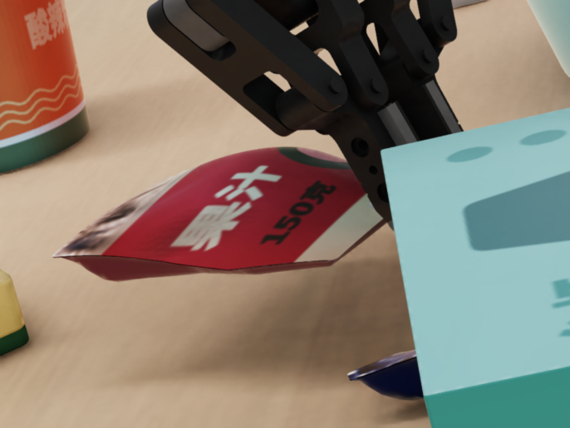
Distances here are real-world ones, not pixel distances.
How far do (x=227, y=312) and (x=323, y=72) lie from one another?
0.15 metres

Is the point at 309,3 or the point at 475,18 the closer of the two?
the point at 309,3

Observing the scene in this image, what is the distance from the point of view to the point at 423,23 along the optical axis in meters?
0.58

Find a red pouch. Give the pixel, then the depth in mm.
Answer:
(245, 193), 589 mm

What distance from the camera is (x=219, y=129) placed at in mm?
868

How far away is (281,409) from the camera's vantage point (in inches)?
22.27

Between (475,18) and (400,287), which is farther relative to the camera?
(475,18)

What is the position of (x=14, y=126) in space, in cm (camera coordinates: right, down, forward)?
(-13.2, -4.2, 88.1)

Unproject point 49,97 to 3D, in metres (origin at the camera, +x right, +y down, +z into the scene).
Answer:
(-0.115, -0.057, 0.887)

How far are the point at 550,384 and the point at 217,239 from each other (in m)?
0.25

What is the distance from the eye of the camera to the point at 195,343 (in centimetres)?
63.1

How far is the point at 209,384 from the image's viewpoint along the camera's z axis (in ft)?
1.96

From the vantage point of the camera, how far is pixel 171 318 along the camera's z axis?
0.66 m

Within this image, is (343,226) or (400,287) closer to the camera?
(343,226)

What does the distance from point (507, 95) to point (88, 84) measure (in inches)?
11.61

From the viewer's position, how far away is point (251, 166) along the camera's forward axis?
1.970ft

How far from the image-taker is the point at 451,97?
82.3 centimetres

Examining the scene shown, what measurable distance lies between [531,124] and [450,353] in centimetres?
13.0
